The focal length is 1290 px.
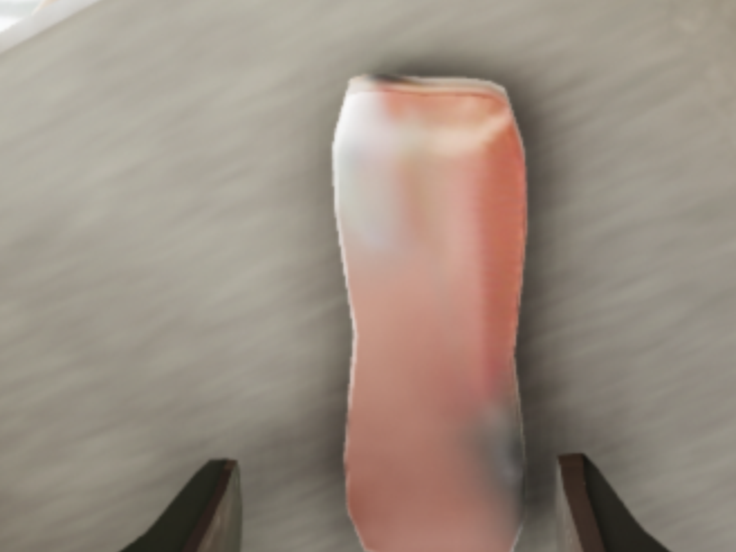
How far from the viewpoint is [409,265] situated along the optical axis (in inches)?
7.34

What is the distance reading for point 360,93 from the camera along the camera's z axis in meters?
0.175

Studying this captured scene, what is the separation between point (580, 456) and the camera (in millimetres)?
206

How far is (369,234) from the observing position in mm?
184

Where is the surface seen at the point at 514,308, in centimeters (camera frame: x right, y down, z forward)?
(2.2, 0.5, 18.9)

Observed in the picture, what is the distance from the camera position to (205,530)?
0.602ft

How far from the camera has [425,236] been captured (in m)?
0.184

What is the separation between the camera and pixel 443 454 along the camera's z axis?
202 mm

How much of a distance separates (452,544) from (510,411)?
28 mm

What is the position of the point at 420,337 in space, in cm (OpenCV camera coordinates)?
(0.8, 0.9, 19.2)

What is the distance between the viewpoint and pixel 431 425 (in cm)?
20.0

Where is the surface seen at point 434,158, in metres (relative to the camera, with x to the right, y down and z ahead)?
(0.009, -0.016, 0.178)

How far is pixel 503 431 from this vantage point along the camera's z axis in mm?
200
